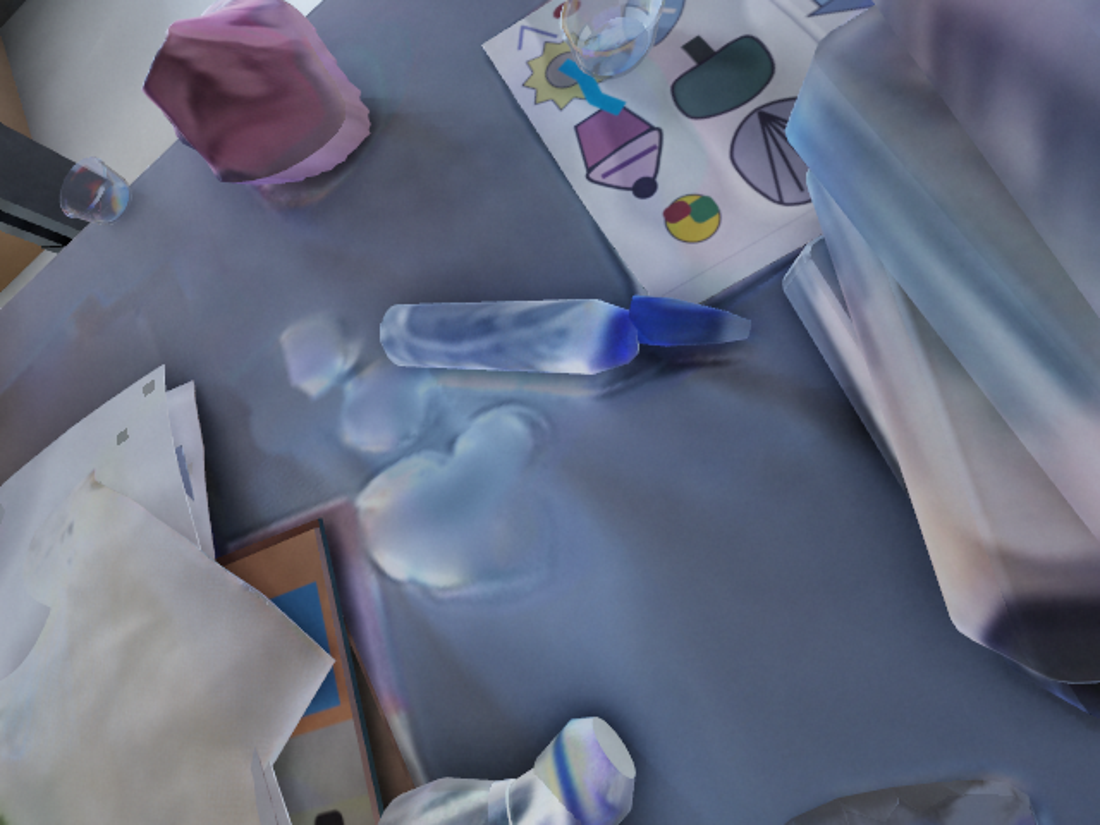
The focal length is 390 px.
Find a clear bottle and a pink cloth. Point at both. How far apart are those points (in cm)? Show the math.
Clear bottle: pixel (487, 327), depth ~ 14.4 cm
Pink cloth: pixel (244, 69), depth ~ 17.9 cm
Difference in the image plane ~ 17.1 cm
Depth difference = 17.9 - 14.4 = 3.5 cm
Total distance = sqrt(difference in the image plane**2 + depth difference**2) = sqrt(17.1**2 + 3.5**2) = 17.5 cm
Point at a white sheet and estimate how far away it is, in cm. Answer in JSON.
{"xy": [128, 468], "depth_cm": 19.1}
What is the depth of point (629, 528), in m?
0.148
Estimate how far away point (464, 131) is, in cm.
19.2
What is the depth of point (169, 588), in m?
0.166
